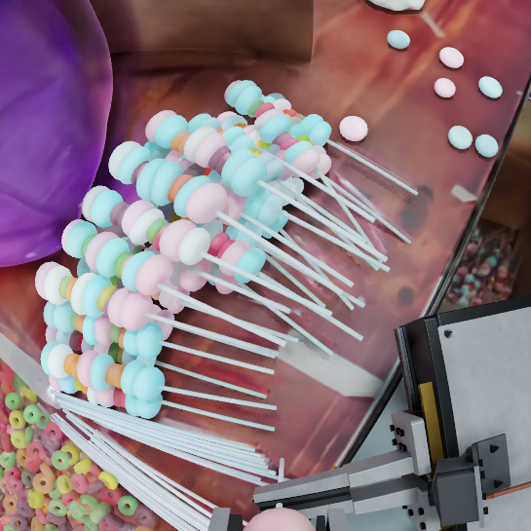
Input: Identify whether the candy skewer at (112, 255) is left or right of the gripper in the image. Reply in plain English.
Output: The candy skewer at (112, 255) is positioned to the gripper's left.
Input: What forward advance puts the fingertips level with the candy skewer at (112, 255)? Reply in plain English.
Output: Looking down the gripper's axis, the fingertips are behind the candy skewer at (112, 255) by 16.8 centimeters.
